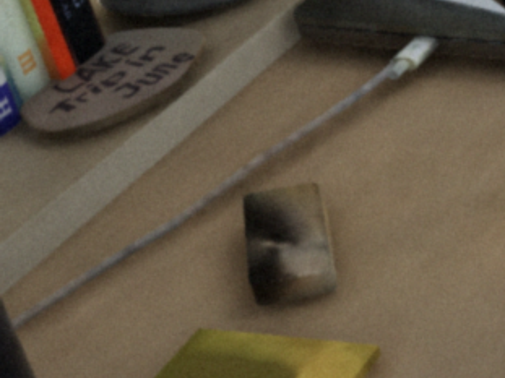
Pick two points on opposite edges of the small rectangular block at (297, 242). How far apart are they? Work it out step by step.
Physical span ≈ 3.0 cm
Edges: (247, 250), (329, 238)
Apparent span = sqrt((329 - 247)^2 + (250 - 238)^2) = 83 px
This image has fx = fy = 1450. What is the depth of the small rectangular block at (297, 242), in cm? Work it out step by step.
Depth = focal length * physical span / apparent span = 1450 * 3.0 / 83 = 52.4 cm
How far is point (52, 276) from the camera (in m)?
0.550
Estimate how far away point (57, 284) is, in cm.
54.4
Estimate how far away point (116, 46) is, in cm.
66.3
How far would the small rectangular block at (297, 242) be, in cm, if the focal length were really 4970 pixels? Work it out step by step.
Depth = focal length * physical span / apparent span = 4970 * 3.0 / 83 = 179.6 cm
